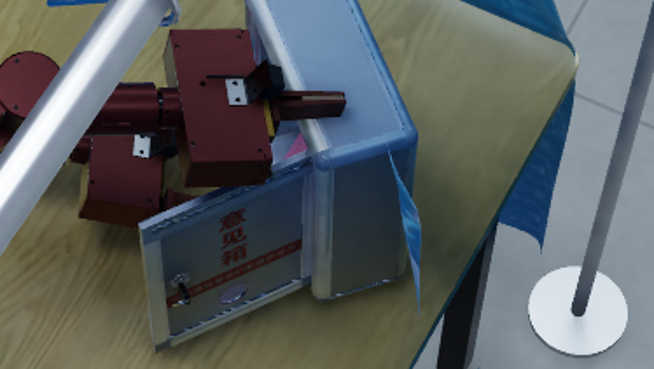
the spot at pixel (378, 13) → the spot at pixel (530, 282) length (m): 0.78
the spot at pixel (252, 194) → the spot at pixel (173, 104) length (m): 0.12
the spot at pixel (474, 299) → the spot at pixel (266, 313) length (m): 0.62
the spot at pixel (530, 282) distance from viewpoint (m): 2.93
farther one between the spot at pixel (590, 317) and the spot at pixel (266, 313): spot at pixel (590, 317)
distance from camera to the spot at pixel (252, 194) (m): 1.86
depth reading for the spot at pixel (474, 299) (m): 2.64
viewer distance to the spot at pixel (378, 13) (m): 2.26
